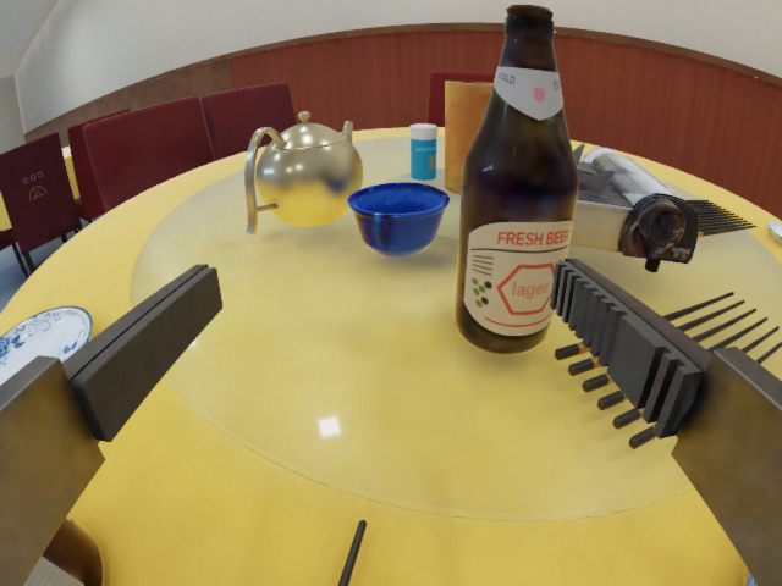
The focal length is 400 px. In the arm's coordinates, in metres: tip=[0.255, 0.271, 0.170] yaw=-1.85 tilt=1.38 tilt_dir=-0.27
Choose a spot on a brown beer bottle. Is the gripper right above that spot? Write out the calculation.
Brown beer bottle: at (500, 180)
Spot straight below the gripper: (395, 537)
Gap right in the image ~ 0.060 m
Gap up in the image ~ 0.120 m
Image right, in the arm's axes = (cos(yaw), sin(yaw)) = (cos(-1.85), sin(-1.85)) = (-0.276, -0.961)
Image up, in the arm's axes = (-sin(yaw), cos(yaw)) = (0.961, -0.276)
Move = gap right * image right + gap up * image up = 0.060 * (-0.276, -0.961) + 0.120 * (0.961, -0.276) = (0.099, -0.091) m
Goal = tip + move = (0.255, 0.271) + (0.099, -0.091) = (0.354, 0.180) m
Length of the move = sqrt(0.099**2 + (-0.091)**2) = 0.134 m
Lined up (within 0.02 m)? 0.134 >= 0.02, so no
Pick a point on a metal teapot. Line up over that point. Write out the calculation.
Metal teapot: at (309, 195)
Spot straight below the gripper: (395, 537)
Gap right in the image ~ -0.087 m
Gap up in the image ~ 0.322 m
Image right, in the arm's axes = (cos(yaw), sin(yaw)) = (cos(-1.85), sin(-1.85)) = (-0.276, -0.961)
Image up, in the arm's axes = (-sin(yaw), cos(yaw)) = (0.961, -0.276)
Move = gap right * image right + gap up * image up = -0.087 * (-0.276, -0.961) + 0.322 * (0.961, -0.276) = (0.333, -0.005) m
Goal = tip + move = (0.255, 0.271) + (0.333, -0.005) = (0.588, 0.266) m
Length of the move = sqrt(0.333**2 + (-0.005)**2) = 0.333 m
Lined up before moving (within 0.02 m)? 0.333 >= 0.02, so no
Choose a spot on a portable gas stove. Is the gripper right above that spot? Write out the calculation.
Portable gas stove: at (626, 224)
Spot straight below the gripper: (395, 537)
Gap right in the image ~ 0.222 m
Gap up in the image ~ 0.225 m
Image right, in the arm's axes = (cos(yaw), sin(yaw)) = (cos(-1.85), sin(-1.85)) = (-0.276, -0.961)
Image up, in the arm's axes = (-sin(yaw), cos(yaw)) = (0.961, -0.276)
Move = gap right * image right + gap up * image up = 0.222 * (-0.276, -0.961) + 0.225 * (0.961, -0.276) = (0.155, -0.275) m
Goal = tip + move = (0.255, 0.271) + (0.155, -0.275) = (0.410, -0.004) m
Length of the move = sqrt(0.155**2 + (-0.275)**2) = 0.316 m
Lined up (within 0.02 m)? 0.316 >= 0.02, so no
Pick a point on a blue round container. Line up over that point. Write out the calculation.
Blue round container: at (409, 232)
Spot straight below the gripper: (395, 537)
Gap right in the image ~ 0.018 m
Gap up in the image ~ 0.253 m
Image right, in the arm's axes = (cos(yaw), sin(yaw)) = (cos(-1.85), sin(-1.85)) = (-0.276, -0.961)
Image up, in the arm's axes = (-sin(yaw), cos(yaw)) = (0.961, -0.276)
Move = gap right * image right + gap up * image up = 0.018 * (-0.276, -0.961) + 0.253 * (0.961, -0.276) = (0.238, -0.087) m
Goal = tip + move = (0.255, 0.271) + (0.238, -0.087) = (0.493, 0.184) m
Length of the move = sqrt(0.238**2 + (-0.087)**2) = 0.253 m
Lined up before moving (within 0.02 m)? 0.253 >= 0.02, so no
